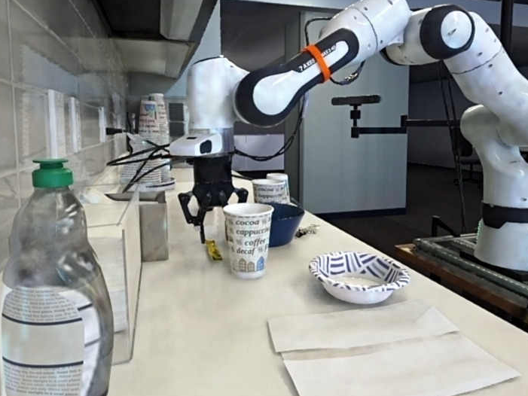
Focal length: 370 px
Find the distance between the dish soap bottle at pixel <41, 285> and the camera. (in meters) 0.298
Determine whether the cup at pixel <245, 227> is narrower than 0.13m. Yes
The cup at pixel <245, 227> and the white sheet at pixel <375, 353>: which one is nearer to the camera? white sheet
